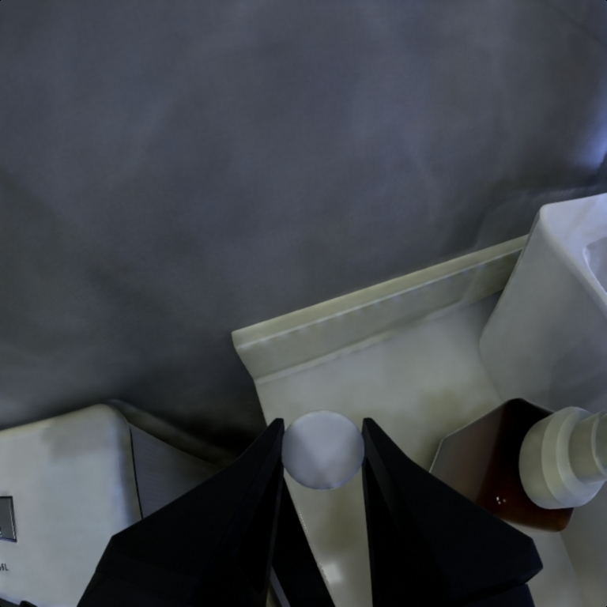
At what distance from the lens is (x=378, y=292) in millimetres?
190

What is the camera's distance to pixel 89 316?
127 mm

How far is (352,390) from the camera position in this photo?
219 mm

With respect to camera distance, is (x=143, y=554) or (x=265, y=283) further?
(x=265, y=283)

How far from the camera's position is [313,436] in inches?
3.83

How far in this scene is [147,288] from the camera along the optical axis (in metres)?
0.129

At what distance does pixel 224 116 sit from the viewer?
0.273ft

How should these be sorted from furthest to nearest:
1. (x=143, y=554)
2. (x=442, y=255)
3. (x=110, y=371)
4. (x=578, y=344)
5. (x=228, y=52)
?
(x=442, y=255) > (x=110, y=371) > (x=578, y=344) > (x=228, y=52) > (x=143, y=554)

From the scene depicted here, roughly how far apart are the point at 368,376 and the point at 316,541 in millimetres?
132

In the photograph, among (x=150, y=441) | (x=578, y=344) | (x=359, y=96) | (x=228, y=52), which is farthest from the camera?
(x=150, y=441)

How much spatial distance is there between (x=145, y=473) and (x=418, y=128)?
302 millimetres

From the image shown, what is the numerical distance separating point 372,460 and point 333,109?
120mm

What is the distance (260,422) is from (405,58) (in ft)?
1.244

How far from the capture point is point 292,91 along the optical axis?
0.273 ft

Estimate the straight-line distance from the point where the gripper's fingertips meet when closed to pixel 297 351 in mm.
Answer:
99

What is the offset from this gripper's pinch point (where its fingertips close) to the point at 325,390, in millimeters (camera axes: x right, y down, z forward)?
(9, 20, 117)

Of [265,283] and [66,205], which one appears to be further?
[265,283]

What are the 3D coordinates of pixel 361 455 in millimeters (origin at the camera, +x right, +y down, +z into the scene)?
(20, 53, 92)

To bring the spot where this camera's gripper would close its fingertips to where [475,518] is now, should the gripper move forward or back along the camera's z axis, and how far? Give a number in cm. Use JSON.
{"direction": "back", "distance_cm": 6.6}

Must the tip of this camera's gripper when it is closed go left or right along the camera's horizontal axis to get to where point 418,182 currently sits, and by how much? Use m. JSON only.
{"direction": "right", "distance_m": 0.051}

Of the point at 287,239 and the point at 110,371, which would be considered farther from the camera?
the point at 110,371

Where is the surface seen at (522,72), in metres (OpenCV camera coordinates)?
(0.113, -0.119, 0.088)

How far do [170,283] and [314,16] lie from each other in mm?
127

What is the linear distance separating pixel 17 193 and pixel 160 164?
0.195 feet

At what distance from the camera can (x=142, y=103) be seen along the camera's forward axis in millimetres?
69

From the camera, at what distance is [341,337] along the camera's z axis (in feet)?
0.678

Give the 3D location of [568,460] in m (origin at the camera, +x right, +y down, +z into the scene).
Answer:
(0.093, 0.055, 0.063)
